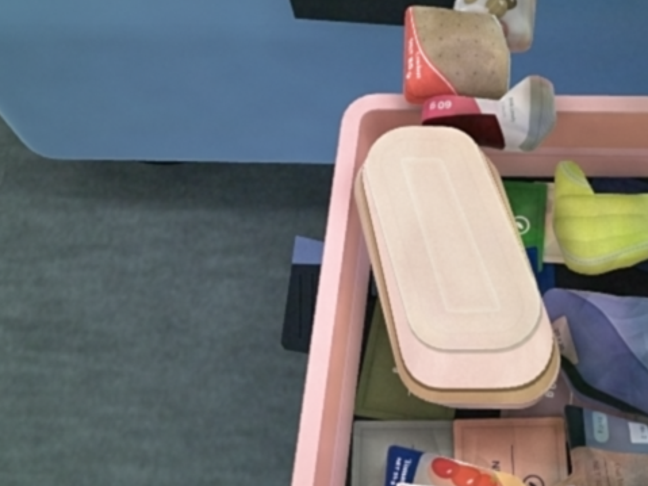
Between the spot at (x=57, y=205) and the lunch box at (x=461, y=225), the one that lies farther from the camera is the spot at (x=57, y=205).
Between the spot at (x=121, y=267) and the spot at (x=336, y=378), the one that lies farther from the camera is the spot at (x=121, y=267).
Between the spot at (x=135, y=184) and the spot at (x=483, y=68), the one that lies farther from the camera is the spot at (x=135, y=184).
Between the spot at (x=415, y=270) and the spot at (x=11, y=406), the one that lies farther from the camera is the spot at (x=11, y=406).
